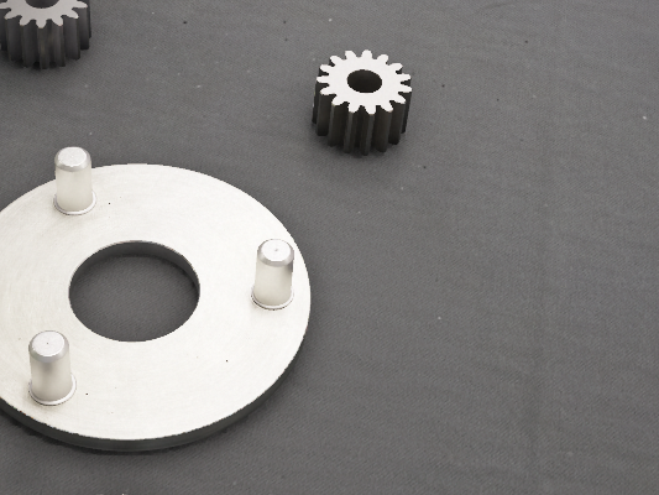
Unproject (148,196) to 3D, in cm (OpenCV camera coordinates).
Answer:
(-7.5, -2.1, 58.2)

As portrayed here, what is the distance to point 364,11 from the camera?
2.249ft

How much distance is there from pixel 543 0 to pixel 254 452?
304 millimetres

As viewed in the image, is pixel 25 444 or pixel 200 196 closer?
pixel 25 444

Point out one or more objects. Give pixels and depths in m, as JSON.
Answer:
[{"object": "silver carrier plate", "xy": [215, 353], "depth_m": 0.531}]

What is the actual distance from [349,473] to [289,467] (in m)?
0.021

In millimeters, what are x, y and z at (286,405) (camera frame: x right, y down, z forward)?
(-16, 58, 529)

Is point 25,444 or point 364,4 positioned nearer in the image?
point 25,444

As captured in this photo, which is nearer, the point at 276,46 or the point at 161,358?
the point at 161,358

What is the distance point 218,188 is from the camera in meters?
0.588

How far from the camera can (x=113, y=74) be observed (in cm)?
64.0

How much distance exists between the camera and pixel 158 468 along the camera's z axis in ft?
1.660

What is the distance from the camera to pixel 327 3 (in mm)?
688

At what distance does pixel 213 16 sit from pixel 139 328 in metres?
0.192

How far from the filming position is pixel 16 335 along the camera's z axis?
52.9 centimetres

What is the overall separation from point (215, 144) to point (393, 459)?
173 millimetres

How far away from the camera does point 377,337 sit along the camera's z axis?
1.815ft

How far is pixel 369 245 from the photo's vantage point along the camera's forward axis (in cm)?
58.4
